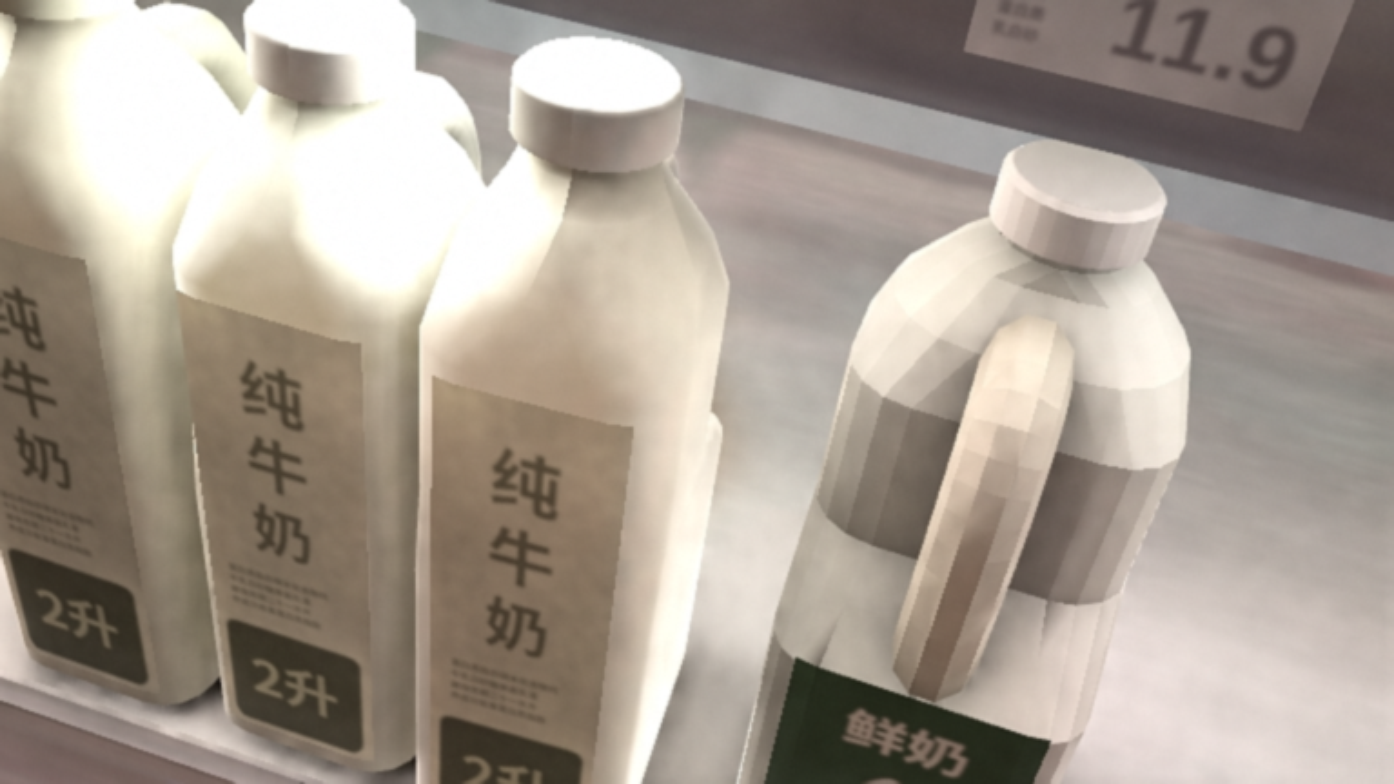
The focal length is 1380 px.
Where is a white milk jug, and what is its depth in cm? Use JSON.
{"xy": [979, 472], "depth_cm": 34.0}
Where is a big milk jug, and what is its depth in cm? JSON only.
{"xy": [583, 300], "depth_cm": 31.4}
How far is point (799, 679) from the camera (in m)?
0.394
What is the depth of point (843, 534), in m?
0.398
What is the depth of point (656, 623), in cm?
38.6
